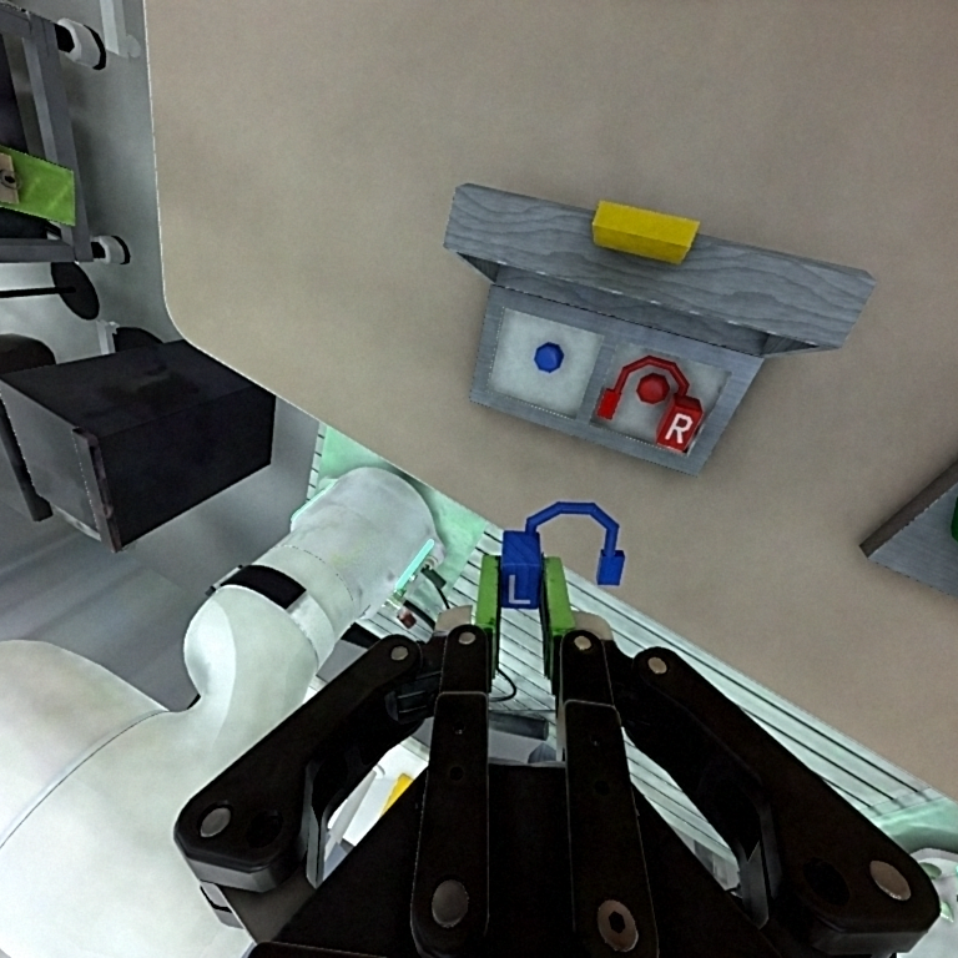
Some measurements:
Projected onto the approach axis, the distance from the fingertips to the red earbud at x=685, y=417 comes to 78 mm.
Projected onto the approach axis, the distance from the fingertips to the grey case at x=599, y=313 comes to 105 mm.
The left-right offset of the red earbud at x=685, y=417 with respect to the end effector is 83 mm right.
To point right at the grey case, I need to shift 39 mm right and 90 mm up.
